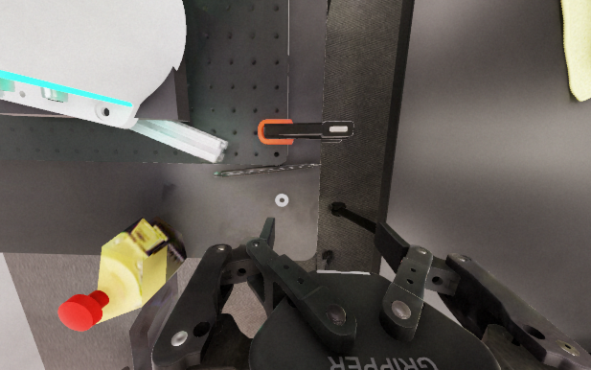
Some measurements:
- Which one is farther, camera-wise: the point at <423, 108> or the emergency stop box seen at <120, 283>?
- the point at <423, 108>
- Which one is farther, camera-wise: the point at <80, 9> or the yellow cloth seen at <589, 71>?
- the yellow cloth seen at <589, 71>
- Which one is farther, camera-wise: the point at <156, 118> or the point at <437, 156>?
- the point at <437, 156>
